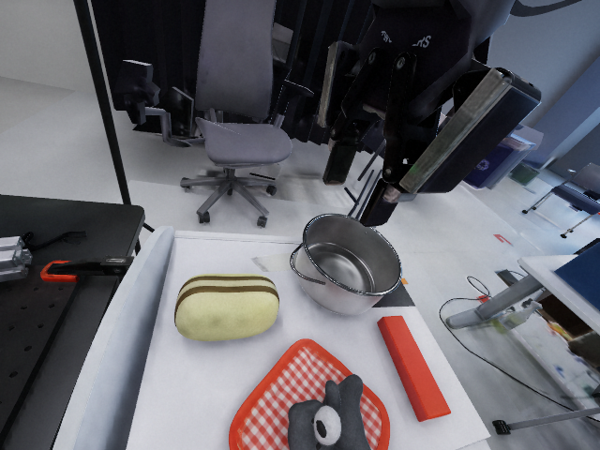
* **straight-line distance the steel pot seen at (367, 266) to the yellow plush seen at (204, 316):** 22.8 cm
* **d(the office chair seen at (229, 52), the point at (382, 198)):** 158.4 cm
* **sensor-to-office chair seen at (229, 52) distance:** 132.9 cm
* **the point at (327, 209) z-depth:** 190.7 cm
